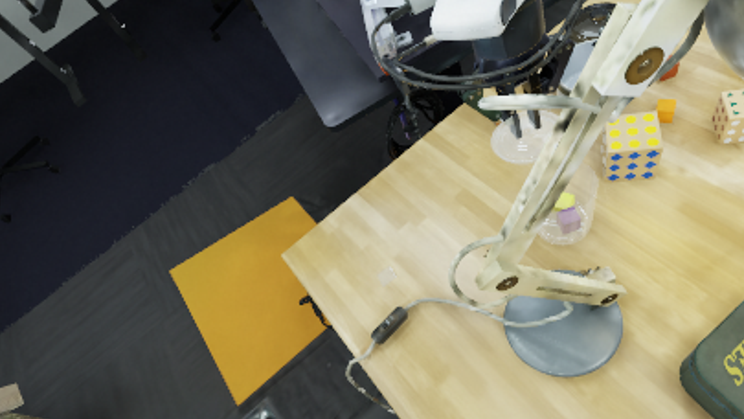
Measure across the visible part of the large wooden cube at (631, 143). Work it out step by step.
True size ≈ 9.5 cm
Endpoints: (628, 114), (635, 179)
Size in the image = sqrt((635 - 628)^2 + (179 - 114)^2) = 65 px
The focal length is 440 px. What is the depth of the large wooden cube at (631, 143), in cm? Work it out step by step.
Distance from the camera = focal length * true size / size in the image = 440 * 9.5 / 65 = 64.3 cm
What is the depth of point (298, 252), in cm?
79.5
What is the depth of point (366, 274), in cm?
72.9
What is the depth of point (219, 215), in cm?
202.2
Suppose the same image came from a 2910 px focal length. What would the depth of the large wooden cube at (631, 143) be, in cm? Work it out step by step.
Distance from the camera = focal length * true size / size in the image = 2910 * 9.5 / 65 = 425.3 cm
